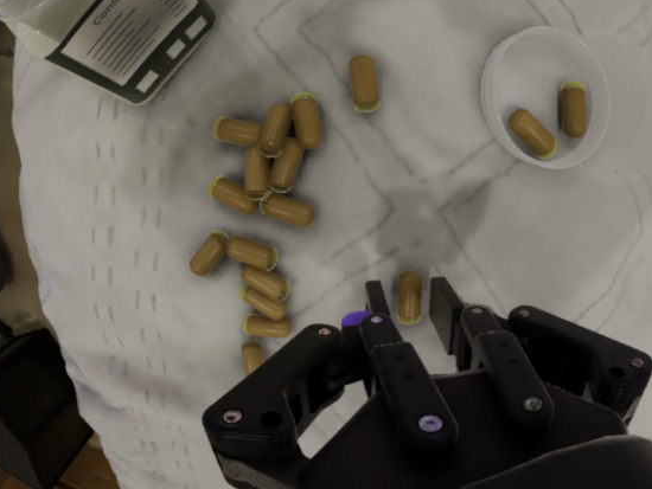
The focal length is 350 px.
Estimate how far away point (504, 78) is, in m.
0.140
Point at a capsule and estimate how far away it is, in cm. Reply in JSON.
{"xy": [308, 135], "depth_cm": 16.1}
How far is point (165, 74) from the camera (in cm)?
15.8
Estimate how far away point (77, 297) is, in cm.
18.1
